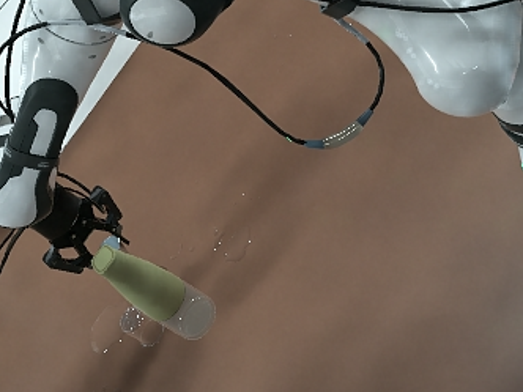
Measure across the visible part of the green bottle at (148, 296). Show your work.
Actual size ≈ 7.0 cm
Opposite edges: (140, 311), (165, 270)
Apparent size = √((165 − 140)² + (311 − 270)²) = 48 px
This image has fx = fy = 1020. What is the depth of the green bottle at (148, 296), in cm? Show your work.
Distance from the camera = focal length × actual size / apparent size = 1020 × 7.0 / 48 = 148.8 cm
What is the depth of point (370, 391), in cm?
135.7
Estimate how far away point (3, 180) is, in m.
1.244
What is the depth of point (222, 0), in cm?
105.3
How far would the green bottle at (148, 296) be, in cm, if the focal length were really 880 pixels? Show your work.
Distance from the camera = focal length × actual size / apparent size = 880 × 7.0 / 48 = 128.3 cm
